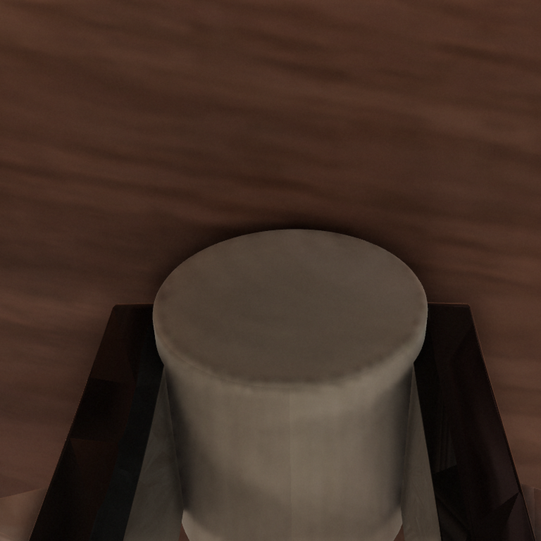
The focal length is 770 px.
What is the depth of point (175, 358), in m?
0.073
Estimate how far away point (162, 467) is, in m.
0.075
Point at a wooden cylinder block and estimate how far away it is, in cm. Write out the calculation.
Position in the image: (287, 313)
Edge pixels: (167, 384), (411, 384)
Span in the image = 411 - 167 = 244 px
Real span ≈ 2.4 cm
Depth = focal length · real span / span in the image = 770 · 2.4 / 244 = 7.6 cm
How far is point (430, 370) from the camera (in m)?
0.075
